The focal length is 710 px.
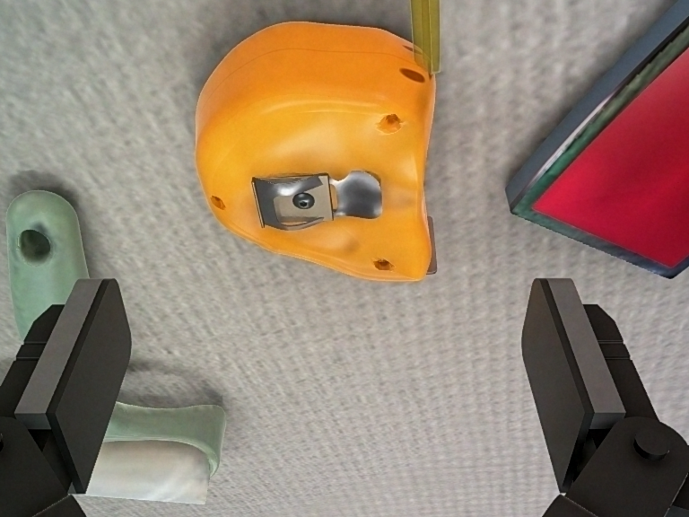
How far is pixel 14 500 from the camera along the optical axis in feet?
0.33

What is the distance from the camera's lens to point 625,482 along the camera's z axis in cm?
10.3

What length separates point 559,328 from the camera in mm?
130

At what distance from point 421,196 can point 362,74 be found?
0.124ft

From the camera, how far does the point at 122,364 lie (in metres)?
0.15

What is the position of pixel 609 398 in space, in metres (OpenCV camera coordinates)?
(0.044, 0.023, 0.117)

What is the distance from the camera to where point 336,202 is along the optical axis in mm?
194

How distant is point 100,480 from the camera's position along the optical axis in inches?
13.46

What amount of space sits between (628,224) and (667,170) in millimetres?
26

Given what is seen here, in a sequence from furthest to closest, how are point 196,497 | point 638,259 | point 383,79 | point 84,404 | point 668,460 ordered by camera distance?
1. point 196,497
2. point 638,259
3. point 383,79
4. point 84,404
5. point 668,460

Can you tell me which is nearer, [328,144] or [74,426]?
[74,426]

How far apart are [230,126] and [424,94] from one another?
4.9 centimetres

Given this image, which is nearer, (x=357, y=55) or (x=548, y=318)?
(x=548, y=318)

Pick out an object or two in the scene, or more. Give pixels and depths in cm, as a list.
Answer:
- orange tape measure (340,173): 18.5 cm

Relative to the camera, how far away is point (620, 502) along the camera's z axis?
0.10m

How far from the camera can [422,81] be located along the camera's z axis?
17.6 cm

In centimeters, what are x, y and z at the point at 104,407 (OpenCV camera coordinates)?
(-4.7, 2.9, 13.8)

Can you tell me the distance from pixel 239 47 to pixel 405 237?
0.229 feet
